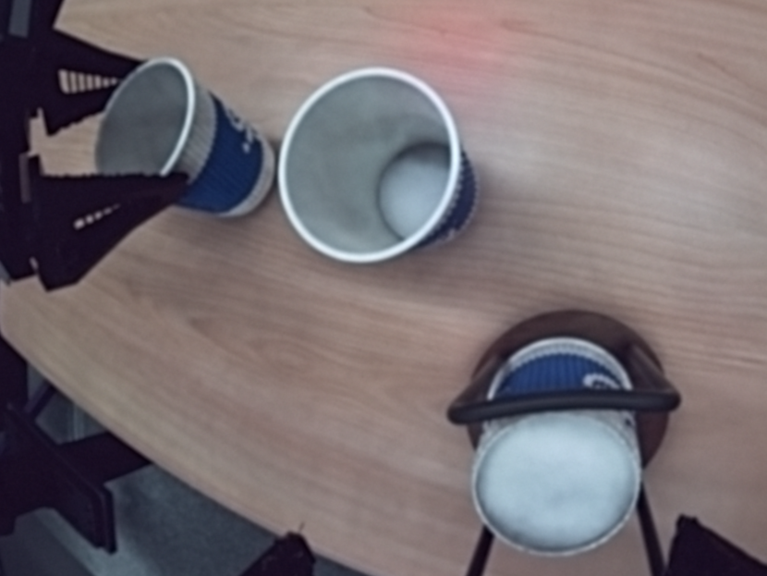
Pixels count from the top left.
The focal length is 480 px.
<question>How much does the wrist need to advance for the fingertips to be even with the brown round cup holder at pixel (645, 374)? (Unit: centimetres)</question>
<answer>~7.3 cm</answer>
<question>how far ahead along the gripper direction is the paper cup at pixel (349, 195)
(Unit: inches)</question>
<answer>~6.6 in</answer>
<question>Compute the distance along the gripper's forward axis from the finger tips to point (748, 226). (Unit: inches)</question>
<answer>~5.9 in</answer>
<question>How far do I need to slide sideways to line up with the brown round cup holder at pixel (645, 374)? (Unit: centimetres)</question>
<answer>right by 6.1 cm</answer>
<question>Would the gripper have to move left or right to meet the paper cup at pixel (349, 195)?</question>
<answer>left</answer>
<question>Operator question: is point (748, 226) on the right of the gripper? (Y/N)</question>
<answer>Y</answer>
